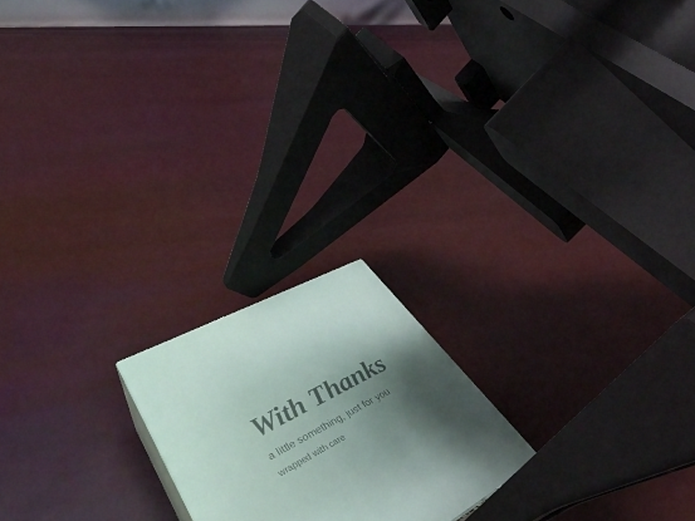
3D distance between the point at (128, 252) and the point at (272, 84) (centimetres): 13.9
the point at (187, 403) camera depth (centimetres): 15.6
est. distance the point at (248, 69) to the point at (187, 403) (centimetres): 23.3
sensor-to-point at (469, 370) distance (centimetres): 21.4
